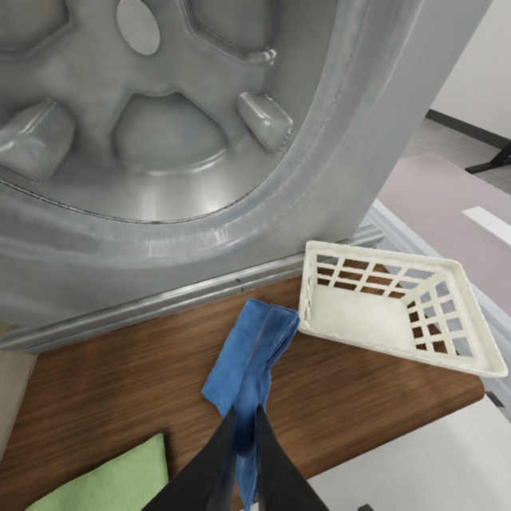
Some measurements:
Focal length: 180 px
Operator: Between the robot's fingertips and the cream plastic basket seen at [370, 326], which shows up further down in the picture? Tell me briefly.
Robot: The robot's fingertips are further down in the picture.
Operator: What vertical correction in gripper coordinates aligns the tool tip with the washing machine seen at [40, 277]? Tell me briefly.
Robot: It's 4.3 cm up in the gripper's frame.
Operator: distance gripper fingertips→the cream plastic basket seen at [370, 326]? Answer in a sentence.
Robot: The distance separating the cream plastic basket from the fingertips is 17.9 cm.
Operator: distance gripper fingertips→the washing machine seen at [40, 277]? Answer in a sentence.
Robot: The distance separating the washing machine seen at [40, 277] from the fingertips is 17.6 cm.
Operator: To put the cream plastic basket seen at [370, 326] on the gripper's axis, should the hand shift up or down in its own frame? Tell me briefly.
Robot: Go down.
